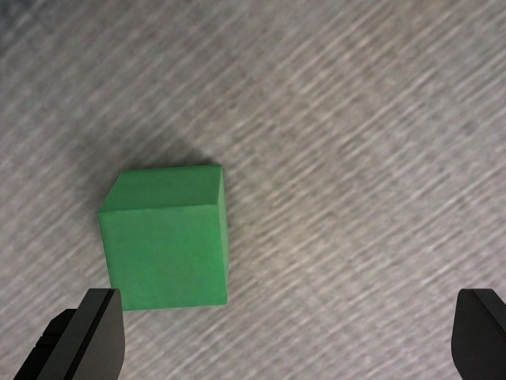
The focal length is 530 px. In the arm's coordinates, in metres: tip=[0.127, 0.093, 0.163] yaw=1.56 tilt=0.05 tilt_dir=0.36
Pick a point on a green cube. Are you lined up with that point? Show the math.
Green cube: pixel (151, 267)
Where the gripper would land: (266, 152)
Error right in the picture ~ -0.052 m
Error up in the picture ~ -0.036 m
Picture right, in the arm's axes = (cos(yaw), sin(yaw)) = (cos(1.56), sin(1.56)) = (0.011, 1.000)
Picture up, in the arm's axes = (-sin(yaw), cos(yaw)) = (-1.000, 0.011)
Move = error right * picture right + error up * picture up = -0.052 * (0.011, 1.000) + (-0.036) * (-1.000, 0.011) = (0.035, -0.052) m
Target = tip + move = (0.127, 0.093) + (0.035, -0.052) = (0.162, 0.041) m
Length of the move = sqrt(0.035**2 + (-0.052)**2) = 0.063 m
Lined up (within 0.02 m)? 0.063 >= 0.02, so no
